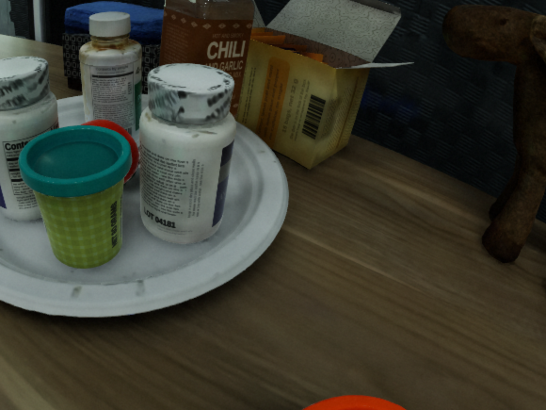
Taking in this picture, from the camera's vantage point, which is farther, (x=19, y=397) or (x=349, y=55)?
(x=349, y=55)

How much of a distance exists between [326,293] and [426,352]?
62 millimetres

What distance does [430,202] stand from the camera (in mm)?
281

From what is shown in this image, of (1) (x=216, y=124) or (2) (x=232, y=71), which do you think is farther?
(2) (x=232, y=71)

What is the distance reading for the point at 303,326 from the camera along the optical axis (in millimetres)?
166

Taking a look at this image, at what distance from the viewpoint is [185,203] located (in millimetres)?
170

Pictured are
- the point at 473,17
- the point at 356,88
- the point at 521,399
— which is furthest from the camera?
the point at 356,88

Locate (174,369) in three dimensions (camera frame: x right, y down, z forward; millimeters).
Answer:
(-37, 67, 134)

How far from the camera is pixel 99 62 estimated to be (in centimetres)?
19.1

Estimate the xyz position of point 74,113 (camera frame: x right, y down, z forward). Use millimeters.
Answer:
(-153, -72, 252)

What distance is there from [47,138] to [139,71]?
0.093 m

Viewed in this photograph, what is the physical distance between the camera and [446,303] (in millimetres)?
196

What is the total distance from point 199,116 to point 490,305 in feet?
0.667

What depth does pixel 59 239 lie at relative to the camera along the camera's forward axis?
14.5 centimetres

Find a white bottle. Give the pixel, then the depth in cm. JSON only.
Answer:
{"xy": [178, 162], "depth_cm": 15.6}

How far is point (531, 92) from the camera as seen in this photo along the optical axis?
0.199 m

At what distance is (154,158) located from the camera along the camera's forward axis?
6.20 inches

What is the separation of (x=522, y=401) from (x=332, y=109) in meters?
0.220
